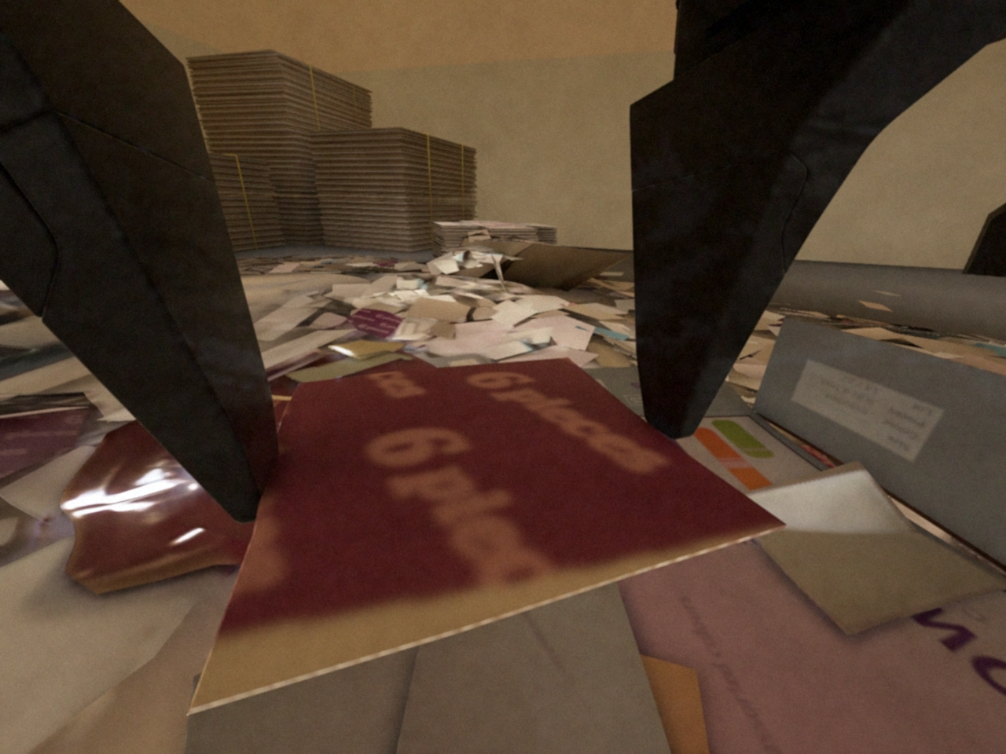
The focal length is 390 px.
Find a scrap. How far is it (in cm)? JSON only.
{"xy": [362, 347], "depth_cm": 52.1}
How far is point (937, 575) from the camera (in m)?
0.170
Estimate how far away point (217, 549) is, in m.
0.191
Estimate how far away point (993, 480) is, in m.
0.181
